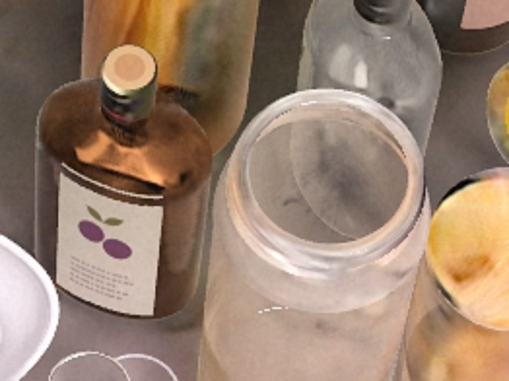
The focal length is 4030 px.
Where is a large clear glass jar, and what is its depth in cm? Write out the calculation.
Pixel: (292, 197)
Edge pixels: (210, 256), (409, 305)
Size in pixels = sqrt((409 - 210)^2 + (305 - 256)^2) = 205 px
Real size: about 10.6 cm
Depth = focal length * real size / size in pixels = 4030 * 10.6 / 205 = 208.4 cm
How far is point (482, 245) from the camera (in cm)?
202.8
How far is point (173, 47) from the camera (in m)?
2.144
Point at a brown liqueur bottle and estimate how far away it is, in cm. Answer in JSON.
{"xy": [144, 240], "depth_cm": 213.9}
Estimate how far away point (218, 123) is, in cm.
224.1
